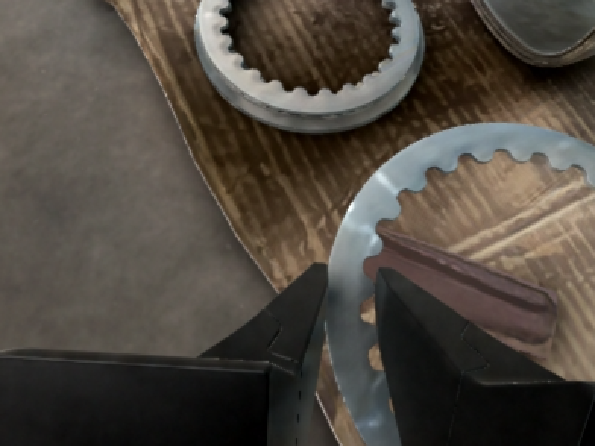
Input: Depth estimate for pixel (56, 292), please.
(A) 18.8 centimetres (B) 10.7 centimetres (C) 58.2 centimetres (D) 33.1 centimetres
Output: A
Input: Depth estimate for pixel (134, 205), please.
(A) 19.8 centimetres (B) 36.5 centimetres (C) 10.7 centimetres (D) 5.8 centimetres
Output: A
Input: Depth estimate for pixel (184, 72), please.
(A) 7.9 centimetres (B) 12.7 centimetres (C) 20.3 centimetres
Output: C
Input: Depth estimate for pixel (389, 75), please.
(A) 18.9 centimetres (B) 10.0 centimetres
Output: A
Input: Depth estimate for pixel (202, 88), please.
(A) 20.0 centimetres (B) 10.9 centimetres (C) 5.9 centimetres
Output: A
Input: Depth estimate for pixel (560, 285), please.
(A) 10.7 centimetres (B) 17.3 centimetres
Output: B
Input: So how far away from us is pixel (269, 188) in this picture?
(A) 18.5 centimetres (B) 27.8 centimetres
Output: A
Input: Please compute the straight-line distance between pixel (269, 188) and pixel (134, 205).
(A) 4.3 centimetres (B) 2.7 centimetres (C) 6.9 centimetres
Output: C
